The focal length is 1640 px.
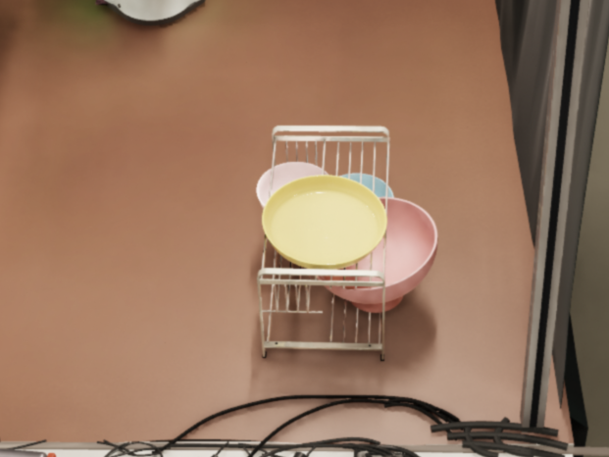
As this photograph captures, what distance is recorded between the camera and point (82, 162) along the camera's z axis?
2.772 metres

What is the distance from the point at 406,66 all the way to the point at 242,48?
0.979 feet

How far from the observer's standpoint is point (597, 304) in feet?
11.383

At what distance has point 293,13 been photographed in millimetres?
3031

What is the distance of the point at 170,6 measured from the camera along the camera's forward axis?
2996 mm

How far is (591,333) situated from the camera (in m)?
3.414

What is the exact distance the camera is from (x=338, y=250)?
238.1 cm

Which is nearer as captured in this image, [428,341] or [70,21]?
[428,341]

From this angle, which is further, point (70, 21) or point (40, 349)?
point (70, 21)

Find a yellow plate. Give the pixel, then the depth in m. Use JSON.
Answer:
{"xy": [317, 236], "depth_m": 2.399}

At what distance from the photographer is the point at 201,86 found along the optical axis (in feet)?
9.503

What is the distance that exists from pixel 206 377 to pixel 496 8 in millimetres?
986

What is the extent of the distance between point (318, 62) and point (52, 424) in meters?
0.888

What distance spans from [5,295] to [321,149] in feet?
1.935

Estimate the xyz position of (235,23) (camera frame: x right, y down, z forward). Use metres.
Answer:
(-0.126, -0.376, 3.016)

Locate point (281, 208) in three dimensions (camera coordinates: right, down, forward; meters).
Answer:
(-0.034, -0.030, 2.439)

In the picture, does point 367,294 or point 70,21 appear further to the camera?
point 70,21

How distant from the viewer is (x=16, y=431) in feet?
7.822

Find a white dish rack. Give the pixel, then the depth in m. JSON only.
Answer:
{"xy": [329, 345], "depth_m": 2.441}
